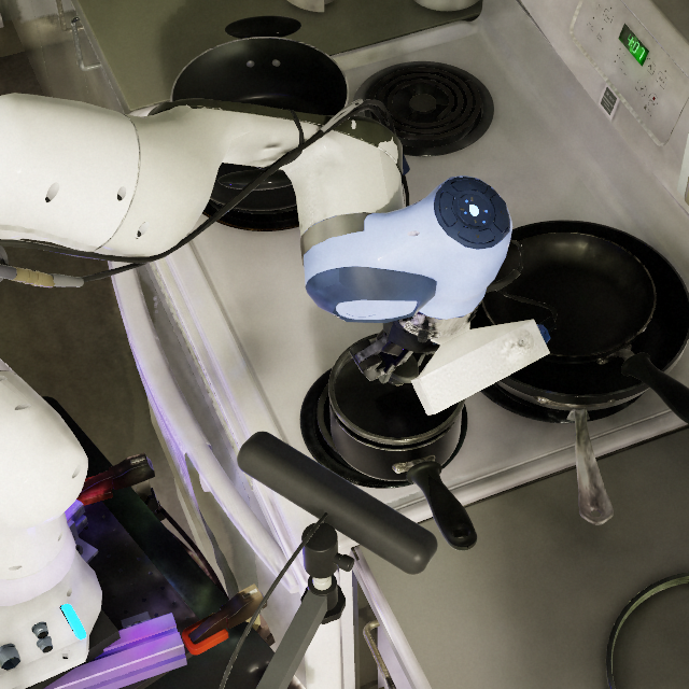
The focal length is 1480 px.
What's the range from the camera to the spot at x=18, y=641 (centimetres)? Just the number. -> 155
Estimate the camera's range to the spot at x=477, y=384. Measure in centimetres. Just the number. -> 138
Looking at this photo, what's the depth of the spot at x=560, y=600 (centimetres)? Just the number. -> 152
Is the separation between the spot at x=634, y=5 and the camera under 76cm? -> No.
